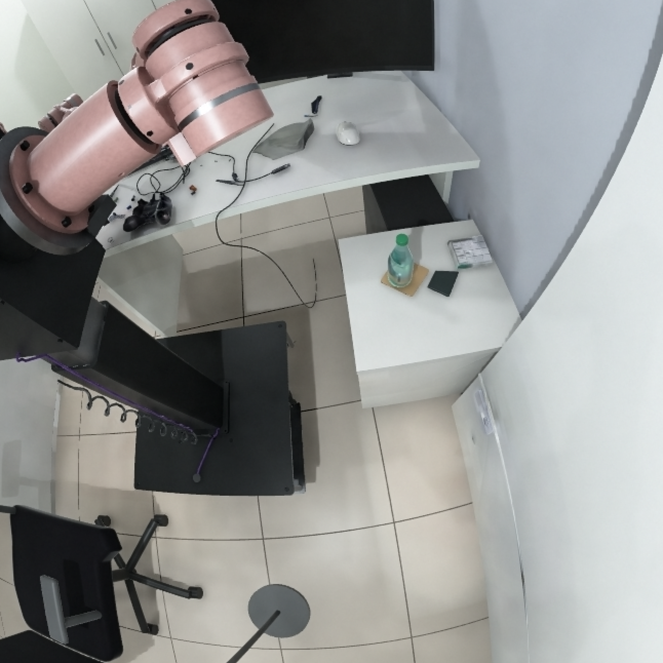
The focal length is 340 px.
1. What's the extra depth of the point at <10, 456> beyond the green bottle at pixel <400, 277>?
0.220 meters
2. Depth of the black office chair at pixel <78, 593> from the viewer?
0.618 meters
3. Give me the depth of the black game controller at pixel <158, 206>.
0.782 meters
